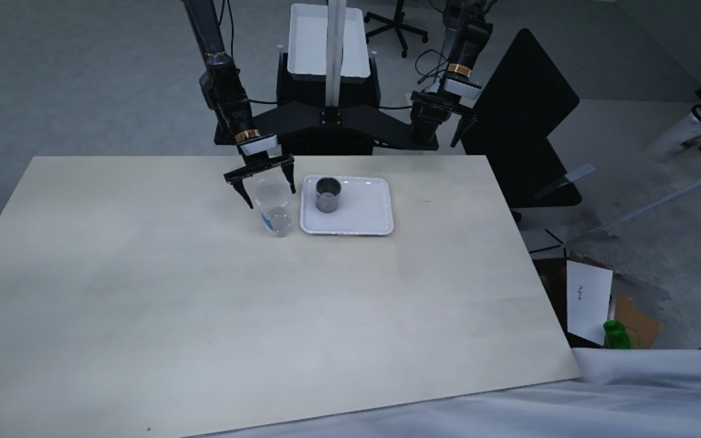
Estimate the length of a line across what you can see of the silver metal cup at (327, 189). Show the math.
Actual size ≈ 10.1 cm
Edge pixels: (326, 213), (329, 177)
Apparent size = √((329 - 326)² + (213 - 177)²) = 36 px
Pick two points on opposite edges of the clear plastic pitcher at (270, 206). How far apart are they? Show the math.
Actual size ≈ 7.0 cm
Edge pixels: (259, 207), (291, 205)
Apparent size = √((291 - 259)² + (207 - 205)²) = 32 px
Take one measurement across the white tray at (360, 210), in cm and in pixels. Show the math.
Actual size ≈ 26.2 cm
Edge pixels: (301, 204), (391, 204)
Apparent size = 391 - 301 = 90 px
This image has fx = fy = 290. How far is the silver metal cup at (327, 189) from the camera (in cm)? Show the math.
Depth = focal length × actual size / apparent size = 290 × 10.1 / 36 = 81.4 cm
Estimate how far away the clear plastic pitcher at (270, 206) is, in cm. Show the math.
Depth = focal length × actual size / apparent size = 290 × 7.0 / 32 = 63.4 cm
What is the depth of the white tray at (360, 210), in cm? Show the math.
Depth = focal length × actual size / apparent size = 290 × 26.2 / 90 = 84.4 cm
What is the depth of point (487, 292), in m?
0.759
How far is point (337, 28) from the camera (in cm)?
69.2
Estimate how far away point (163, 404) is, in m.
0.560
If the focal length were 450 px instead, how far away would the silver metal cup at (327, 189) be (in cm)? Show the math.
Depth = focal length × actual size / apparent size = 450 × 10.1 / 36 = 126.2 cm
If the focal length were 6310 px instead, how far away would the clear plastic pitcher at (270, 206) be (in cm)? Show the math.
Depth = focal length × actual size / apparent size = 6310 × 7.0 / 32 = 1380.3 cm
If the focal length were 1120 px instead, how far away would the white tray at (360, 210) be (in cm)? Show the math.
Depth = focal length × actual size / apparent size = 1120 × 26.2 / 90 = 326.0 cm
